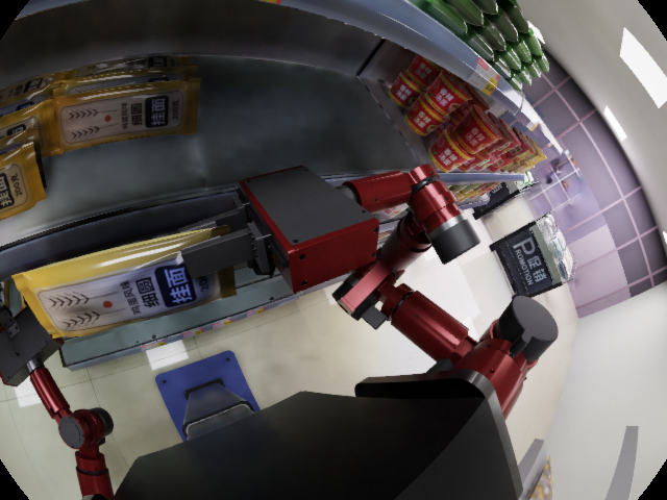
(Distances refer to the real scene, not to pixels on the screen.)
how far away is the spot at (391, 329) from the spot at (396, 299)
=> 1350 mm
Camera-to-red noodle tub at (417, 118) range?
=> Its depth is about 674 mm.
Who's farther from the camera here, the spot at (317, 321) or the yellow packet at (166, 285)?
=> The spot at (317, 321) is the farther one.
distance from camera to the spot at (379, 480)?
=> Around 105 mm.
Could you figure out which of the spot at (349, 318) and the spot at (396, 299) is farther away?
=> Probably the spot at (349, 318).
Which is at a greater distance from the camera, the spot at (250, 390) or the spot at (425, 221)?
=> The spot at (250, 390) is further away.
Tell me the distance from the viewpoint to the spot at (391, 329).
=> It's 1733 mm away.
